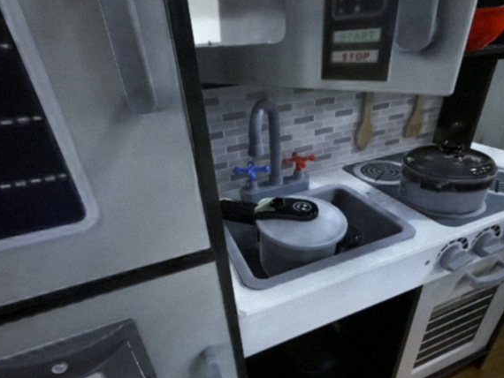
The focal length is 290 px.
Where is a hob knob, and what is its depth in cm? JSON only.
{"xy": [457, 259], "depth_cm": 41.5}
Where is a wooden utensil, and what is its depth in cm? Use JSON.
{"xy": [413, 129], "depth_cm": 63.8}
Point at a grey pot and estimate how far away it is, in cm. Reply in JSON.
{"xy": [430, 194], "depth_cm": 41.5}
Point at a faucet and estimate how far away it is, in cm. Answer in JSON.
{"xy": [274, 117], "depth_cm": 43.9}
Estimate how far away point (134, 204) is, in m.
0.21
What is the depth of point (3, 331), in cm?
22.3
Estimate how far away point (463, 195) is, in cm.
39.7
